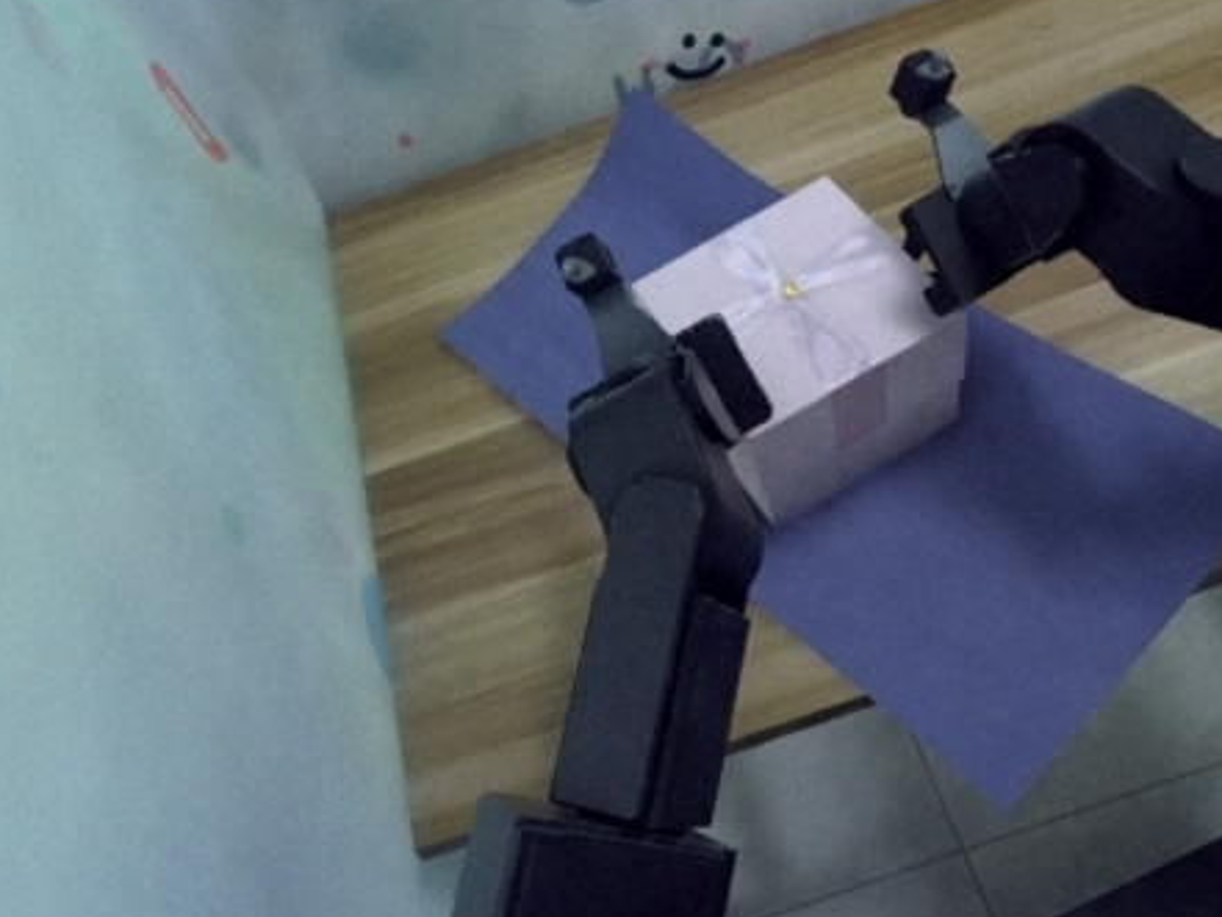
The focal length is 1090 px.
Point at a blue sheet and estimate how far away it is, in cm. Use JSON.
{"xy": [1054, 569], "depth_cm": 68.5}
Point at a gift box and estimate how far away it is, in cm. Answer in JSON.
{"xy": [899, 436], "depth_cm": 73.1}
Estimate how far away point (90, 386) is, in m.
0.484
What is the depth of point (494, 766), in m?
0.704
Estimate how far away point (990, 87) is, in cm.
91.4
